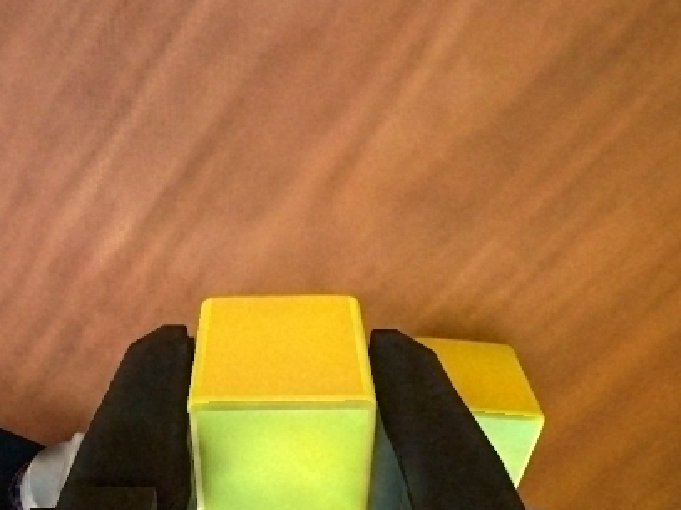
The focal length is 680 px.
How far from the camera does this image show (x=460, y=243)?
17.8 centimetres

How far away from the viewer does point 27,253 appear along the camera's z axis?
0.557 ft

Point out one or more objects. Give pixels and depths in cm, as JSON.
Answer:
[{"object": "yellow cube", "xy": [302, 402], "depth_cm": 10.5}]

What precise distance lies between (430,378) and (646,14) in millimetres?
95

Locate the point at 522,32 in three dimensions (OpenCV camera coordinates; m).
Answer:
(0.039, -0.048, 0.151)

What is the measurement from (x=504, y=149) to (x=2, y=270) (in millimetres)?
130

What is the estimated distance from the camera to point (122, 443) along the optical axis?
9.9cm

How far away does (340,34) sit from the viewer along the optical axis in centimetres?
14.8

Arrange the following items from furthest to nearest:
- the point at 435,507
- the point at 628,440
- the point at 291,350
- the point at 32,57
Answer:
the point at 628,440 > the point at 32,57 > the point at 291,350 > the point at 435,507

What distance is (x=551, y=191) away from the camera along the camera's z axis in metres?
0.173

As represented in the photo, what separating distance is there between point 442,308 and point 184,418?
100mm

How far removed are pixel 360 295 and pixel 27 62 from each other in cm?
10.0

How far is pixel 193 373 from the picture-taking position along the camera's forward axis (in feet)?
0.361

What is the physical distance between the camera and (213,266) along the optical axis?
17.6 cm

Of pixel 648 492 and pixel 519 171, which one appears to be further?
pixel 648 492

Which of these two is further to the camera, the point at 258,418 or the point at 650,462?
the point at 650,462

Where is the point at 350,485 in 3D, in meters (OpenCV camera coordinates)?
(0.001, 0.038, 0.115)

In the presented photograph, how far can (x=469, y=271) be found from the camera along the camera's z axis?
0.183 m
